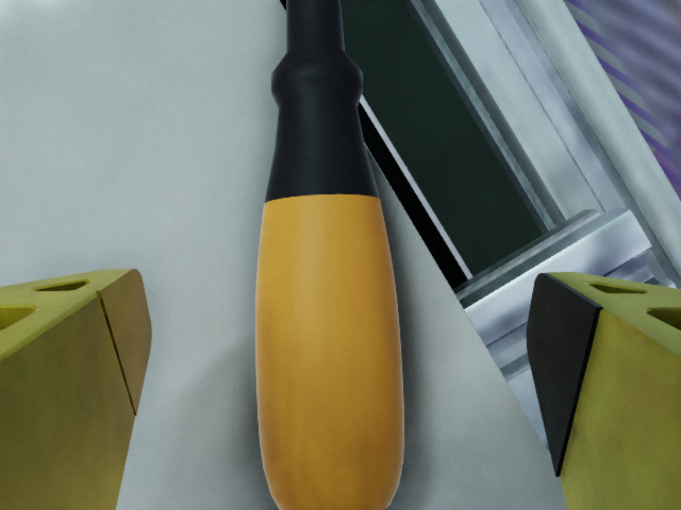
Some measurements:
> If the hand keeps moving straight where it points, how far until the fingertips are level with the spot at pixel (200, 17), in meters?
roughly 0.051 meters
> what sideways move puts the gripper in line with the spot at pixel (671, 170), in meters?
right: 0.098 meters
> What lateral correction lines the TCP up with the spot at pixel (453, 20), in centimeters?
right: 3.0 centimeters
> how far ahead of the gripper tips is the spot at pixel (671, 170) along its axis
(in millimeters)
roughly 98 millimeters
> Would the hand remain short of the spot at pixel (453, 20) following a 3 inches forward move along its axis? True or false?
true
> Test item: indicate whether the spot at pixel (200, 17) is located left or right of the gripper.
left
